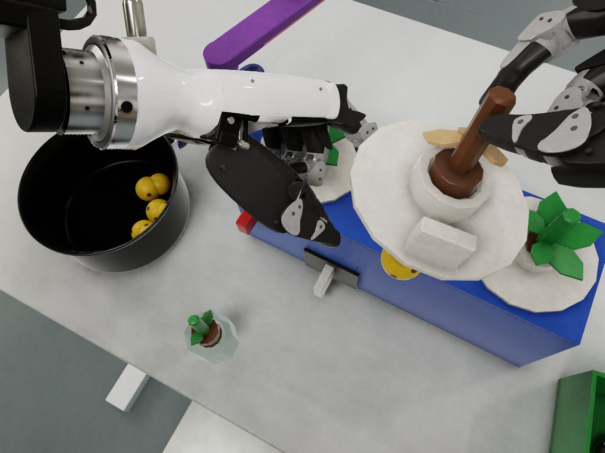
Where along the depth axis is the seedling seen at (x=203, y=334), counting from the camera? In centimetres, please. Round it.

46cm

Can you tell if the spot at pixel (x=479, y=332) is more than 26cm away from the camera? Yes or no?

yes

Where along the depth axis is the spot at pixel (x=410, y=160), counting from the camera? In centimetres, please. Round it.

27cm

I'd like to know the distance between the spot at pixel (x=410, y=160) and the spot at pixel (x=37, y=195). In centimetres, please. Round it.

44cm

